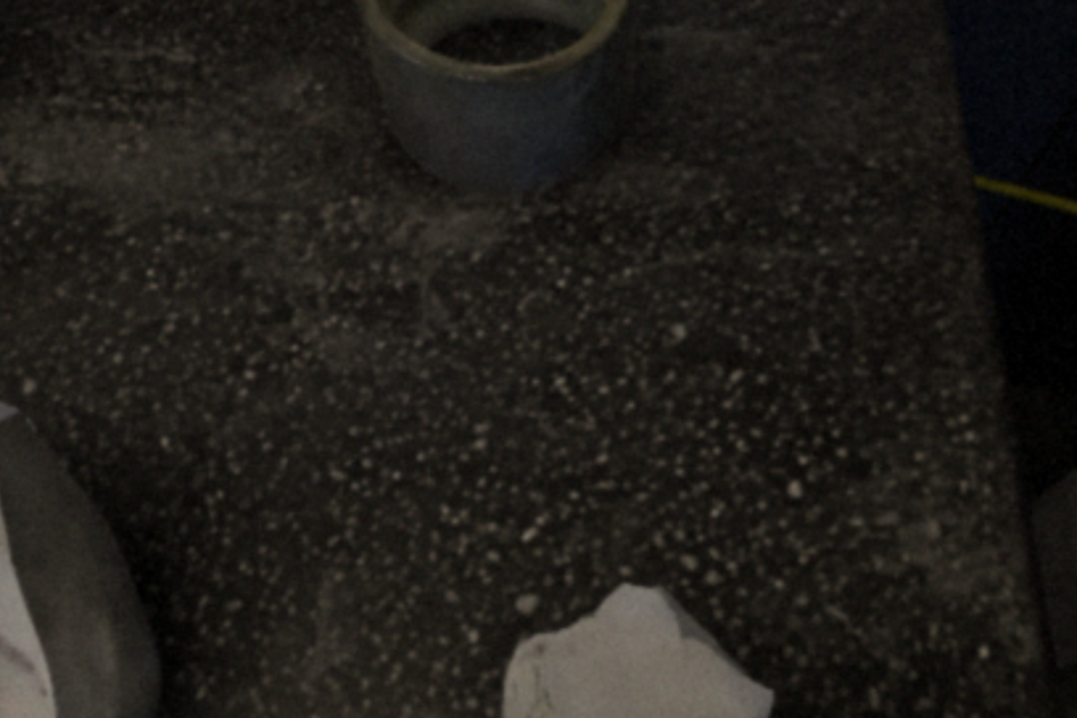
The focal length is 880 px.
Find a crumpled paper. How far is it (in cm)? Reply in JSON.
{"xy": [25, 574], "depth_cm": 15.5}
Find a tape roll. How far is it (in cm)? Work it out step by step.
Pixel: (529, 130)
Endpoints: (364, 39), (633, 39)
Span in the image = 633 - 364 = 269 px
Actual span ≈ 7.6 cm
Distance from the camera = focal length · actual span / span in the image = 880 · 7.6 / 269 = 24.9 cm
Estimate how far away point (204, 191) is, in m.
0.276
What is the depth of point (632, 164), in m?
0.282
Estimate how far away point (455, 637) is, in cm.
20.6
